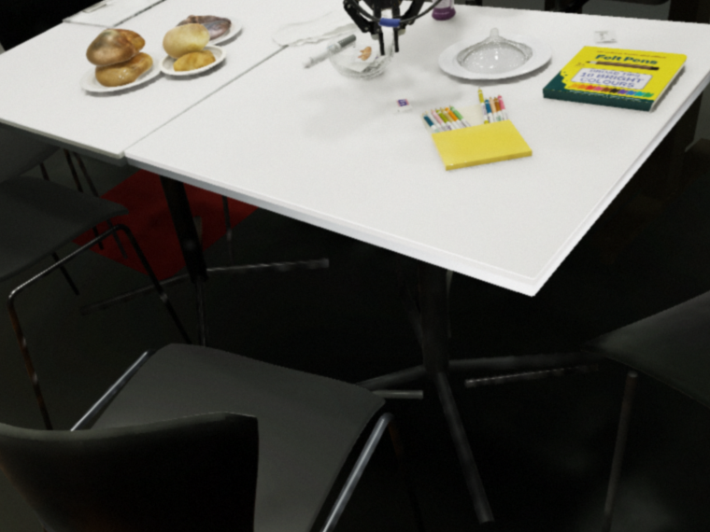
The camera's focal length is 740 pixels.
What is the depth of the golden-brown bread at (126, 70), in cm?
155.5
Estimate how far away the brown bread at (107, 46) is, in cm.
154.3
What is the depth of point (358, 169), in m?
1.116
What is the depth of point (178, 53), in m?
1.545
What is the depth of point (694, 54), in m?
1.194
